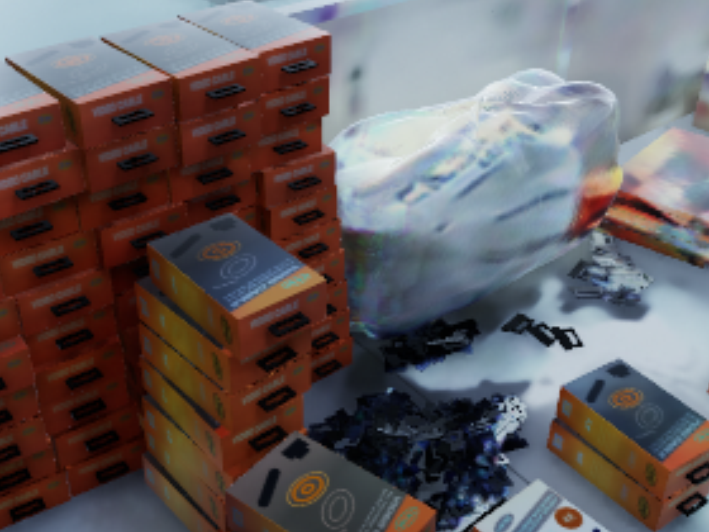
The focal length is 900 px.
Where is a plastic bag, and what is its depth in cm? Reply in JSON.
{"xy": [408, 203], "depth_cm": 112.9}
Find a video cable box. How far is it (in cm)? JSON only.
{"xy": [684, 442], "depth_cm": 97.5}
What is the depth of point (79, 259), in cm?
90.8
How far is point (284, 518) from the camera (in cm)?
76.7
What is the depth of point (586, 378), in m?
1.063
